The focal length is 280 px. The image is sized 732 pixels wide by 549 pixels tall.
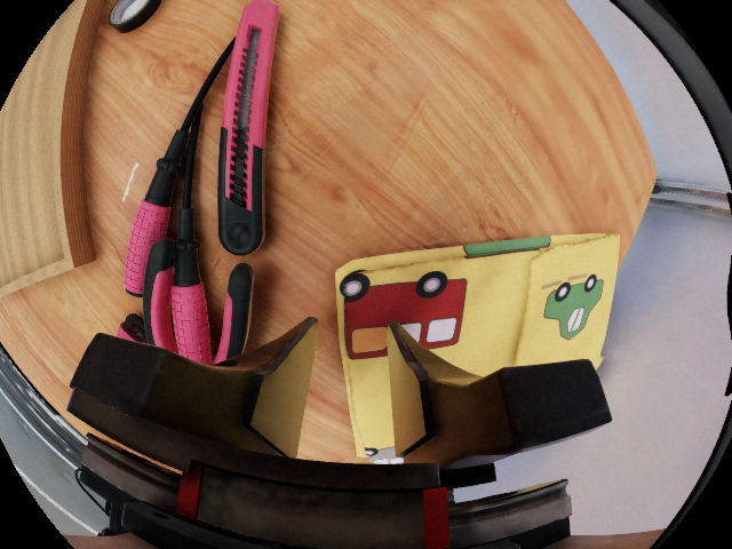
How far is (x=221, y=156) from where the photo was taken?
12.0 cm

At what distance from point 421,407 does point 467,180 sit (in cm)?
14.2

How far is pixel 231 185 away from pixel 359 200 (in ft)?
0.23

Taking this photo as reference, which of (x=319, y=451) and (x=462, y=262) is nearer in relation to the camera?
(x=462, y=262)

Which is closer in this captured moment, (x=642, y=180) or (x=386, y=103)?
(x=386, y=103)

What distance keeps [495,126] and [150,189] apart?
215 millimetres

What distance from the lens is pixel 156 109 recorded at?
11.3cm

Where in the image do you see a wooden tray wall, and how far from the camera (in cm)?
(74, 240), 10.3 cm

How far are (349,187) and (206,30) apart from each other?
0.15 meters

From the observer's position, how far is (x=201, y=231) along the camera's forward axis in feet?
0.46

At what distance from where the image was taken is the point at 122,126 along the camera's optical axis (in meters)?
0.11

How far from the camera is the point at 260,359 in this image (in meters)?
0.08

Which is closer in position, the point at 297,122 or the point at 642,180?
the point at 297,122

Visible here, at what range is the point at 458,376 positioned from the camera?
6.9cm

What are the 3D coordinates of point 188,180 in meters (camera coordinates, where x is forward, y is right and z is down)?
(0.123, -0.097, -0.051)

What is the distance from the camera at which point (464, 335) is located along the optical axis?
17.9 centimetres

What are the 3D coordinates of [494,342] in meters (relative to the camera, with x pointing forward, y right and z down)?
(0.187, 0.096, 0.051)

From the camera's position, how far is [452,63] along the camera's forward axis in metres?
0.14
